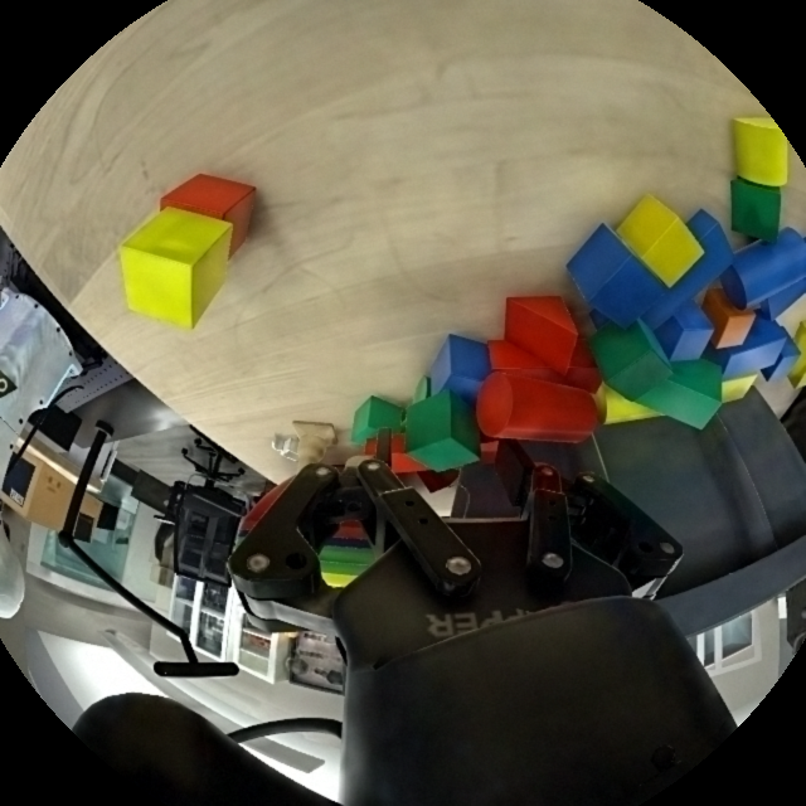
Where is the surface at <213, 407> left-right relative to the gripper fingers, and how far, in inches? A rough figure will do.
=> 7in to the left.
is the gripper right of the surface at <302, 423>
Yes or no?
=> Yes.
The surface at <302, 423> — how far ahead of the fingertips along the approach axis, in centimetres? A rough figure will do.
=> 8cm.
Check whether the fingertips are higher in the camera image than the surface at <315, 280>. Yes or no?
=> No.
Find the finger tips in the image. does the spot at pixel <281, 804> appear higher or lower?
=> Lower.
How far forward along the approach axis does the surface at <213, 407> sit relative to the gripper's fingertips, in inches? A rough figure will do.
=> 3in.
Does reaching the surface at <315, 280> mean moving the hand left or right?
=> Left.
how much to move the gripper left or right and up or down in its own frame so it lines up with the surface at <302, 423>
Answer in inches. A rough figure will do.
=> 4in to the left / 1in down.
